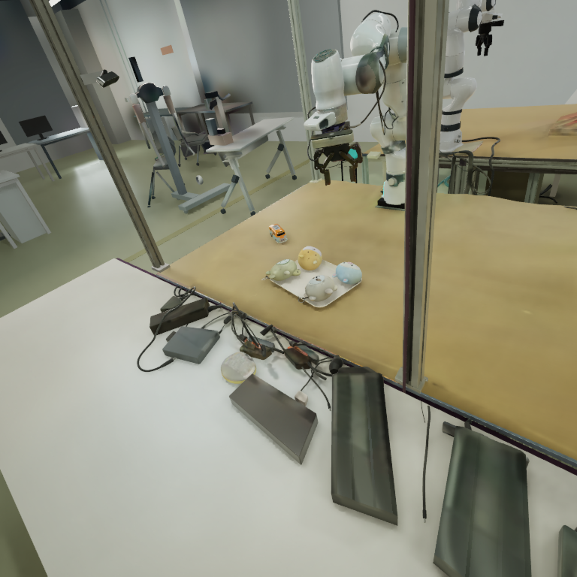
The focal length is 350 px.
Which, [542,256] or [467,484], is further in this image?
[542,256]

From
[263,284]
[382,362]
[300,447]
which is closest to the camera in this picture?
[300,447]

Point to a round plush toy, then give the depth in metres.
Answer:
(309, 259), 1.321 metres

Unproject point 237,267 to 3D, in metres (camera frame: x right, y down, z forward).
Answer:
(-0.216, -0.088, 1.488)

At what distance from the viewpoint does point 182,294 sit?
4.529ft

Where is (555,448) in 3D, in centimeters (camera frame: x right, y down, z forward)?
(52.5, 31.4, 68.7)

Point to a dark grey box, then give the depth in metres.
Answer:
(250,400), 0.883 metres

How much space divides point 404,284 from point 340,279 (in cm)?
54.2

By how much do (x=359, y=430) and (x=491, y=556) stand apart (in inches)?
11.39

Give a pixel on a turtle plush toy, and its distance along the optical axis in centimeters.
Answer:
(285, 267), 129.2 centimeters

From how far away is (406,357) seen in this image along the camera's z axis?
795 millimetres

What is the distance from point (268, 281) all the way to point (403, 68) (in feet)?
3.168

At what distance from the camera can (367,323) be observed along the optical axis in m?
1.069

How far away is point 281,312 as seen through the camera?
46.79 inches

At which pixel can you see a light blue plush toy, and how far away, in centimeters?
(348, 275), 120.0 centimeters

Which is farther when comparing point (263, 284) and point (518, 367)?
point (263, 284)

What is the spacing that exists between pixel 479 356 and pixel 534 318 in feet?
0.728

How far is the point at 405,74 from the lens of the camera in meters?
1.357

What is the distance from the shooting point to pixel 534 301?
1020mm

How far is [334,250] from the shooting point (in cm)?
146.3

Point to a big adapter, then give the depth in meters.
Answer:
(188, 310), 1.236 meters

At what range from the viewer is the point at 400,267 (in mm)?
1278
